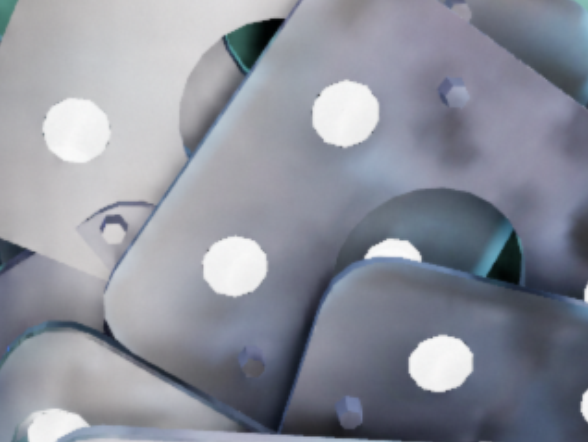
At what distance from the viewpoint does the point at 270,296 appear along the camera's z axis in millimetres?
125

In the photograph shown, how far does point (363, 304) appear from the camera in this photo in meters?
0.12

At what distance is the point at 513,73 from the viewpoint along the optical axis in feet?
0.39

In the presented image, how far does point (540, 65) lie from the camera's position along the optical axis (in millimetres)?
124

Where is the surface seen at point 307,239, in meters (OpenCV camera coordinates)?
(0.001, 0.002, 0.123)

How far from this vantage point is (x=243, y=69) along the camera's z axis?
128 mm

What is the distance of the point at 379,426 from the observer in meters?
0.13

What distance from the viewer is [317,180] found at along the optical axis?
0.12 metres

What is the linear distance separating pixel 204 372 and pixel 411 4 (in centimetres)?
4.3

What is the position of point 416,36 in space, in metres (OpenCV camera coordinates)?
(0.012, -0.017, 0.117)

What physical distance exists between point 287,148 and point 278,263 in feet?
0.04

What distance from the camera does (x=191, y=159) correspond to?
11.9 centimetres

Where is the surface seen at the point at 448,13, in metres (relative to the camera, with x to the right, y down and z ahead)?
(0.014, -0.019, 0.116)

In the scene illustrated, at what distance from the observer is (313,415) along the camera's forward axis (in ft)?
0.41
